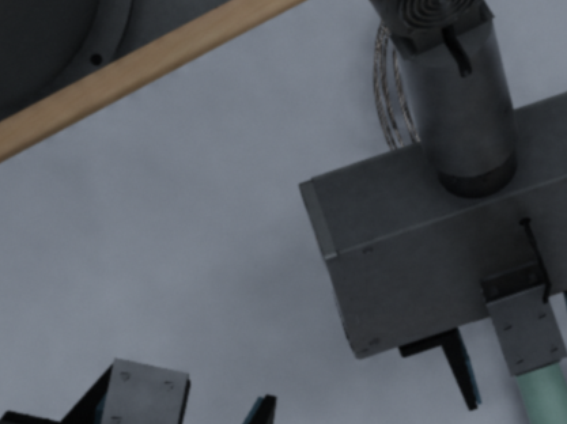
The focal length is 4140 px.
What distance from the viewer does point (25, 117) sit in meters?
2.043

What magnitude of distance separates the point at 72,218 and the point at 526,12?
24.3 centimetres

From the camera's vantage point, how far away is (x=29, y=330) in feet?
6.584

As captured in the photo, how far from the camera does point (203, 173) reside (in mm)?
2016

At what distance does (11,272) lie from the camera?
2.012 meters

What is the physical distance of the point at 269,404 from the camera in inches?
60.21

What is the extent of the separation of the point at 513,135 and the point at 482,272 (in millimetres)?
82

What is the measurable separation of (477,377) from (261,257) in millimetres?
120

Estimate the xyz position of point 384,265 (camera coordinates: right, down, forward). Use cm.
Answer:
(4.4, 2.3, 179.6)

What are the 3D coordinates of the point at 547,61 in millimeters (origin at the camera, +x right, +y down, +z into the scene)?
(128, -73, 2016)

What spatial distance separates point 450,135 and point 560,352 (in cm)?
13.9

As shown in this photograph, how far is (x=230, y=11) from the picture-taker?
2047 millimetres

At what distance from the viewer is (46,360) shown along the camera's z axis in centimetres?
200.4

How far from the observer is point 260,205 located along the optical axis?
79.19 inches

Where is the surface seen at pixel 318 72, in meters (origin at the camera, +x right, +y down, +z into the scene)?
(0.017, -0.068, 2.021)

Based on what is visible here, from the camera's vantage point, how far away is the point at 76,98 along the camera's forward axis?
2.043 meters
